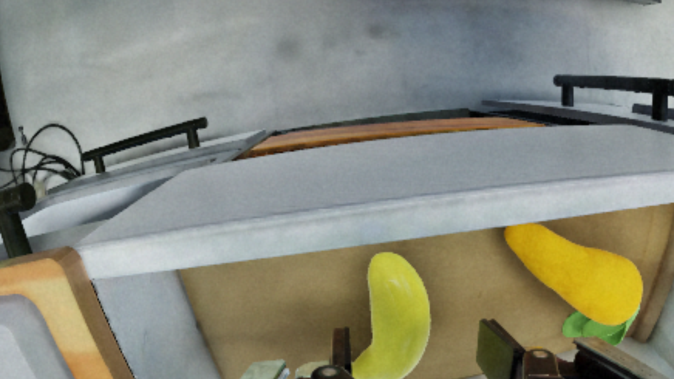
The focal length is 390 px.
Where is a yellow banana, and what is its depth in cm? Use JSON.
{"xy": [393, 359], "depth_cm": 18.7}
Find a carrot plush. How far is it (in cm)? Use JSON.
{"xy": [586, 276], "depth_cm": 17.9}
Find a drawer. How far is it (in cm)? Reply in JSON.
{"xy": [198, 152], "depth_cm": 46.1}
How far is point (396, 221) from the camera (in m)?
0.12
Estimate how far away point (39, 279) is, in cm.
10.9
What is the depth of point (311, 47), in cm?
59.3
